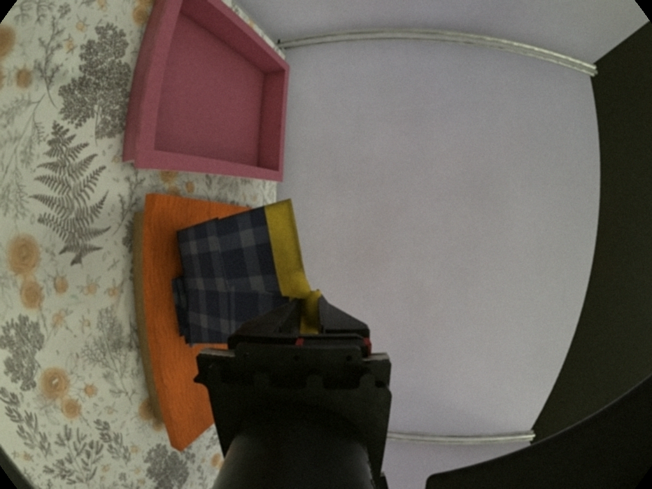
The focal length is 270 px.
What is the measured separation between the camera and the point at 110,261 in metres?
0.261

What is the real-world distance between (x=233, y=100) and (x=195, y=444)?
69.0cm

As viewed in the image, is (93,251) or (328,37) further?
(328,37)

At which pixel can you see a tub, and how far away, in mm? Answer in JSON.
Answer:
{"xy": [224, 77], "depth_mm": 415}

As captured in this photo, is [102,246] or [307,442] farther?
[102,246]

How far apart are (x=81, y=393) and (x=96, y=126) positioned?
31.9 centimetres

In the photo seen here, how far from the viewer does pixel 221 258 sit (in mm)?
235

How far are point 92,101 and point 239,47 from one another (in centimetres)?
32.1

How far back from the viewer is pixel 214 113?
0.413m

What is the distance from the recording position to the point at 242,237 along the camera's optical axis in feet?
0.735

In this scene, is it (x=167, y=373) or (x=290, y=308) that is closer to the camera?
(x=290, y=308)

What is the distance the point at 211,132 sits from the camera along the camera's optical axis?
1.366 feet

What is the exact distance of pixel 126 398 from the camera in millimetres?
266

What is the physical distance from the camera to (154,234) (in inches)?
10.12

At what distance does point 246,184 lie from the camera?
555mm

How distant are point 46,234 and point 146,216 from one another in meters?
0.123

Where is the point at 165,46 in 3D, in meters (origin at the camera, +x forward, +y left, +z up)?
(0.221, 0.191, 0.236)

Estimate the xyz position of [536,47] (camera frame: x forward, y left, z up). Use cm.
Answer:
(43.3, -56.7, 53.1)
